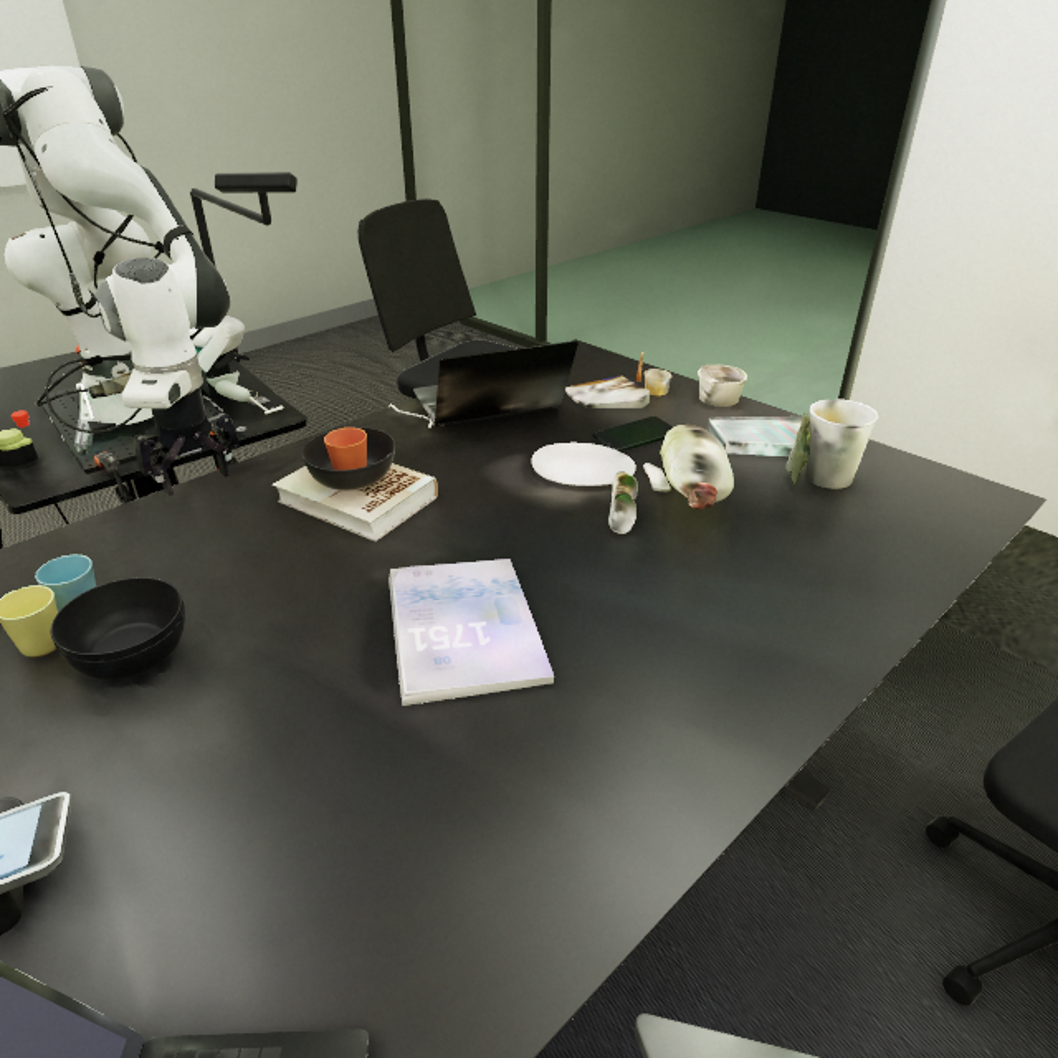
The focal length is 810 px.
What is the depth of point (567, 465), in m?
1.666
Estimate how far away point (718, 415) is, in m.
1.871
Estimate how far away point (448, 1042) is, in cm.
74.8
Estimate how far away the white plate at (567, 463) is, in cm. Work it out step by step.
Physical span: about 20.9 cm
Opposite edges: (532, 464), (634, 464)
Span in the image = 634 - 532 = 102 px
Distance from the camera = focal length * physical span / span in the image = 810 * 20.9 / 102 = 166.0 cm
